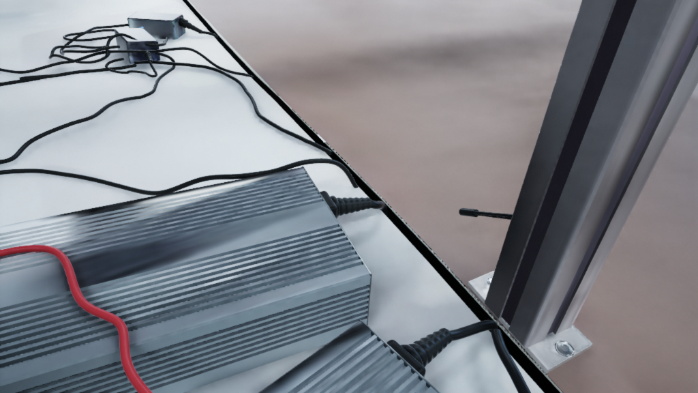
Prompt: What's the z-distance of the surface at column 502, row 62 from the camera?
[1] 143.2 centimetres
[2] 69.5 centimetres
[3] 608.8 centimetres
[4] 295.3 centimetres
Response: [2]

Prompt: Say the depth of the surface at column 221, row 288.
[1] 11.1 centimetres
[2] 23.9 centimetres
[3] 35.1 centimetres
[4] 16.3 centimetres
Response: [2]

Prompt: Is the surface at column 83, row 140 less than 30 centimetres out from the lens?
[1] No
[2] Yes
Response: [1]

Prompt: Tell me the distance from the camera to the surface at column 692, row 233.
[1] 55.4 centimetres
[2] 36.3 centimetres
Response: [2]

